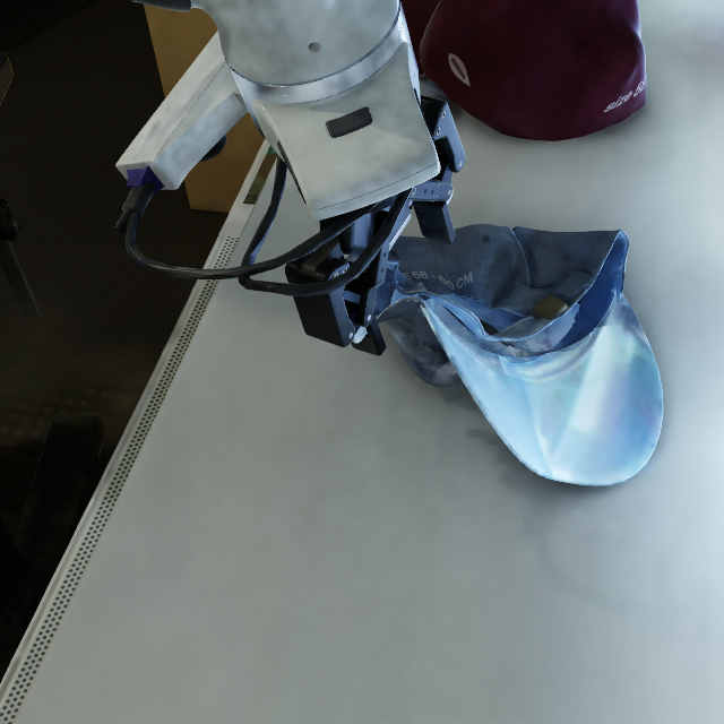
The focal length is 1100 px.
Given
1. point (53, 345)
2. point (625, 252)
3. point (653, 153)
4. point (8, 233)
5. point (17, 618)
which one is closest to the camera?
point (625, 252)

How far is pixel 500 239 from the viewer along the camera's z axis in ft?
2.581

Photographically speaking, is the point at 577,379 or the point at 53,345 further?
the point at 53,345

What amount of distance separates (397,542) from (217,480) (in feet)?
0.408

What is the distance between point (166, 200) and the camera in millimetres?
2137

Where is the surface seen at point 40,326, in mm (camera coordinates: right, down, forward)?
(-563, -62, 1924)

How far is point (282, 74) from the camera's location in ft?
1.619

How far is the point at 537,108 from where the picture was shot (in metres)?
0.903

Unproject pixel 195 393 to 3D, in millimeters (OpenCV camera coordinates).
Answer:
(-114, 21, 751)

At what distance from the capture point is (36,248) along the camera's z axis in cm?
206.5

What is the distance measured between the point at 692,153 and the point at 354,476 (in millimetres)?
415

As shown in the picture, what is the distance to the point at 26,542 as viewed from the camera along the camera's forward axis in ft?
4.883

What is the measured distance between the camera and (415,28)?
0.986m

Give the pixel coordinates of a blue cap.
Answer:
[552,304]

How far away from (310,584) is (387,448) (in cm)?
10.9

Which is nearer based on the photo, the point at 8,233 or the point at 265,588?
the point at 265,588

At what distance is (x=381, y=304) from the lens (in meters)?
0.783

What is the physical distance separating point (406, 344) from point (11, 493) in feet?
3.661
